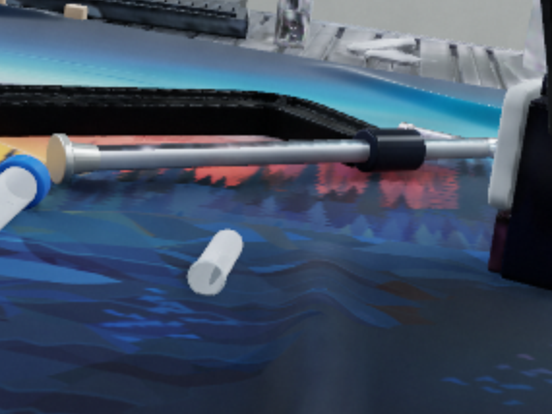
| farther from lens, the small clear plastic tube at x=225, y=248 or the spot at x=109, y=354 | small clear plastic tube at x=225, y=248 |
| distance camera to the spot at x=407, y=260 (centimeters) | 54.9 |
| measured depth of the spot at x=394, y=43 (centimeters) | 116.3 |
